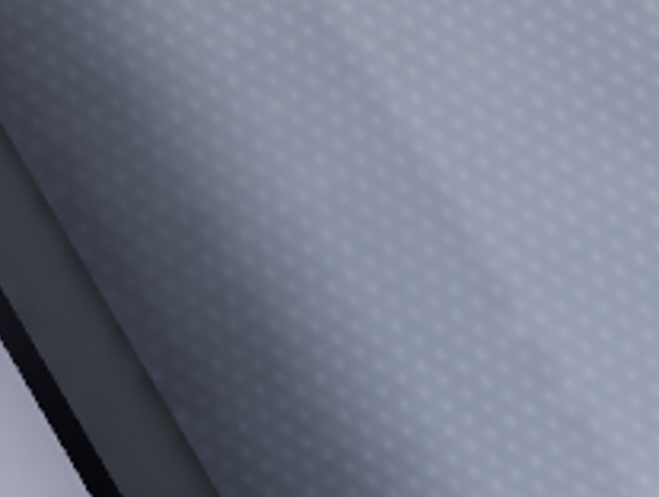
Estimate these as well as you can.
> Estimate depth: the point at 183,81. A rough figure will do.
19 centimeters
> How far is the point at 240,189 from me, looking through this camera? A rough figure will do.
19 centimeters
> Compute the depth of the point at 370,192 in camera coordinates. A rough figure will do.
19 centimeters
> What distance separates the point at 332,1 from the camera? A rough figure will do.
19 centimeters
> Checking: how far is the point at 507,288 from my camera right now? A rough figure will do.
18 centimeters
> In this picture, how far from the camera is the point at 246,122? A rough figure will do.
19 centimeters
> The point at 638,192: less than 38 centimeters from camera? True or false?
true
